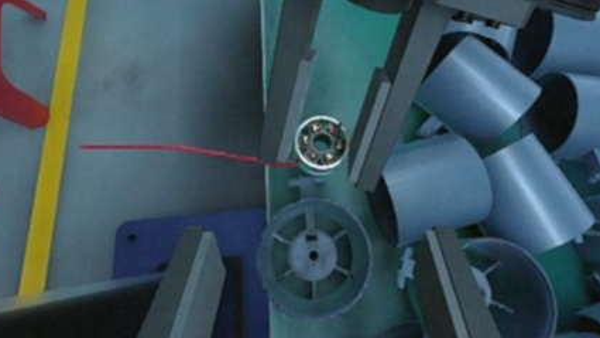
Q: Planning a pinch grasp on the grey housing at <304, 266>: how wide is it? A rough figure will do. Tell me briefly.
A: The grey housing at <304, 266> has a width of 0.05 m.
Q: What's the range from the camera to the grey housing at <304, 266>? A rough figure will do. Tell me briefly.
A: The grey housing at <304, 266> has a depth from the camera of 0.18 m.
